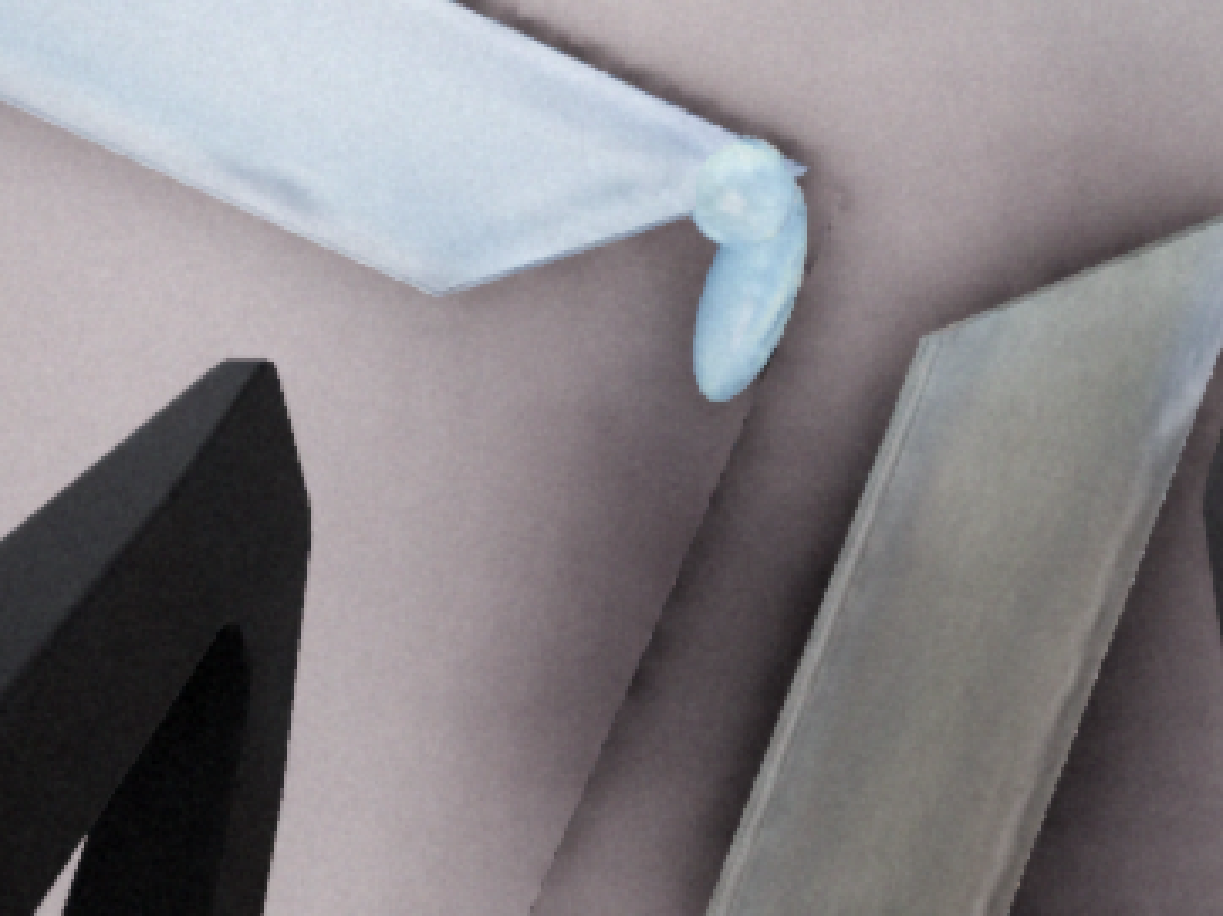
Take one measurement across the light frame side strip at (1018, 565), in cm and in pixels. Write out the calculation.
Actual size ≈ 3.1 cm
Endpoints: (858, 505), (1121, 604)
Size in pixels = √((1121 − 858)² + (604 − 505)²) = 281 px
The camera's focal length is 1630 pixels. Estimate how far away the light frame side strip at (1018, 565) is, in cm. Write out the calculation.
Distance = focal length × actual size ÷ size in pixels = 1630 × 3.1 ÷ 281 = 18.0 cm
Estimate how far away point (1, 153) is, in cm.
17.2
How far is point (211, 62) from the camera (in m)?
0.16
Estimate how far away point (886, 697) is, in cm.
17.7
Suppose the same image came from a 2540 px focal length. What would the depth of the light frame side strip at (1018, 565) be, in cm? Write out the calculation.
Distance = focal length × actual size ÷ size in pixels = 2540 × 3.1 ÷ 281 = 28.0 cm
